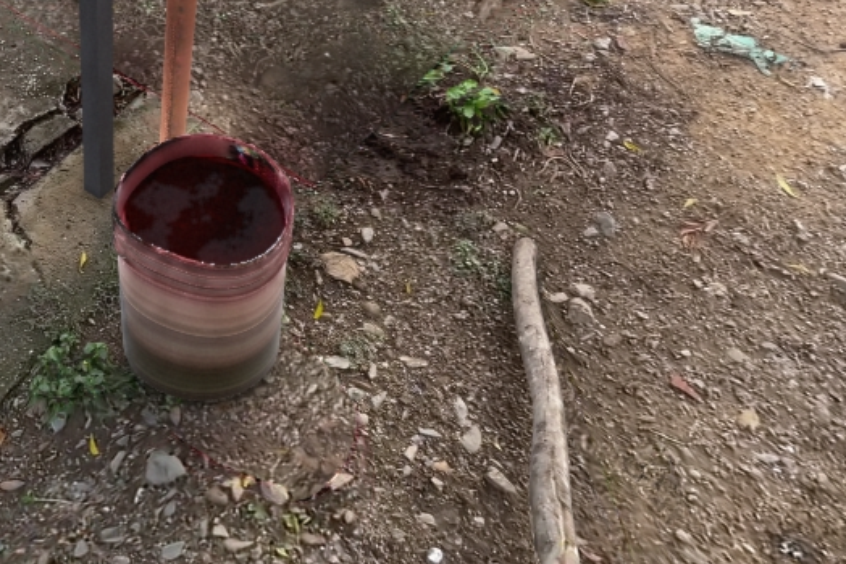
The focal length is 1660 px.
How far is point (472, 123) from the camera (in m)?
3.505
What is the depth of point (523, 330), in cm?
299.2
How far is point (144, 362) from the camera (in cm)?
293.1
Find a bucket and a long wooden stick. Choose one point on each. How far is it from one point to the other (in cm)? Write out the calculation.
Bucket: at (215, 194), depth ≈ 288.8 cm
Long wooden stick: at (533, 351), depth ≈ 291.5 cm
Gap across the image ≈ 62.2 cm
Depth gap = 291.5 - 288.8 = 2.7 cm
Straight-line distance = sqrt(gap across the image^2 + depth gap^2) = sqrt(62.2^2 + 2.7^2) = 62.3 cm
